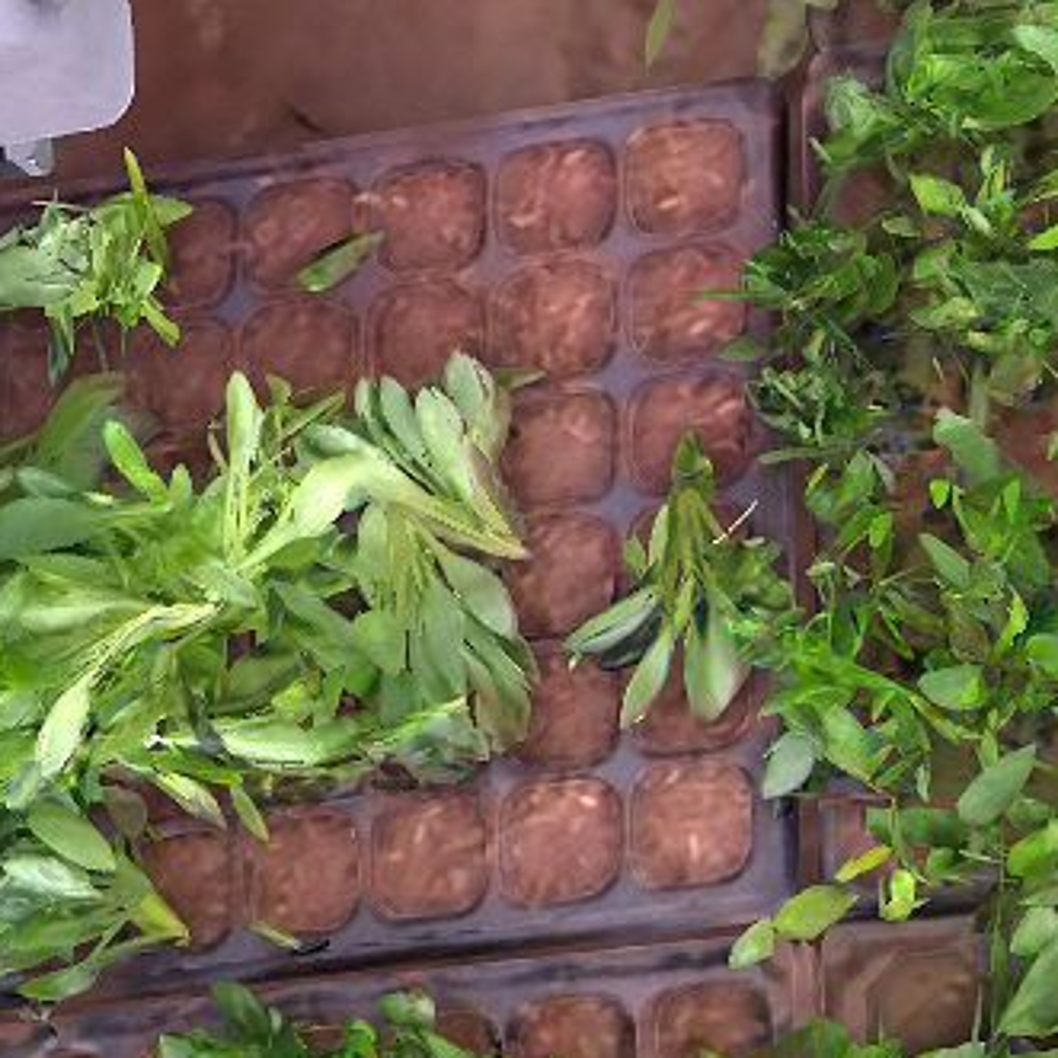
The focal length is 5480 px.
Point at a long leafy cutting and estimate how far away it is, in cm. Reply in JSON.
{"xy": [407, 567], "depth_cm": 167.9}
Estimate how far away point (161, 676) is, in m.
1.656
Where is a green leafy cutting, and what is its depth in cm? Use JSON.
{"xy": [55, 893], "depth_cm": 167.0}
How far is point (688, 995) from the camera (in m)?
1.637
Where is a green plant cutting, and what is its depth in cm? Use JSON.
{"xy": [730, 580], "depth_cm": 165.7}
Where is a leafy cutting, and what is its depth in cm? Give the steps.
Position in the image: (139, 596)
Endpoints: (18, 556), (134, 690)
Apparent size = sqrt((134 - 18)^2 + (690 - 556)^2) = 177 px
True size: about 5.5 cm
Distance = focal length * true size / apparent size = 5480 * 5.5 / 177 = 170.3 cm
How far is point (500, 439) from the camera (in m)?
1.693
